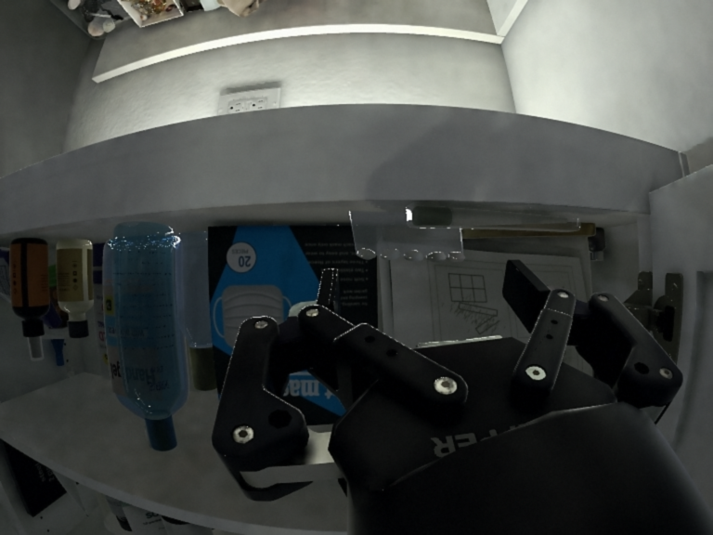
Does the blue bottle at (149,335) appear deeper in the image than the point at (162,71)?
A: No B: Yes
A
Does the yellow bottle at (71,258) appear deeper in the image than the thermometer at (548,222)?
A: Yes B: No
A
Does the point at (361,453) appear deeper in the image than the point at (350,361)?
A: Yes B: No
B
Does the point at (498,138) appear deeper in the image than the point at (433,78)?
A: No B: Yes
A
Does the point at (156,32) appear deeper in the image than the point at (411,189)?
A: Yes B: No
A
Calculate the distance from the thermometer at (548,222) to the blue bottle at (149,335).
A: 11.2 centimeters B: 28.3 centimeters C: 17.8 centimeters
B
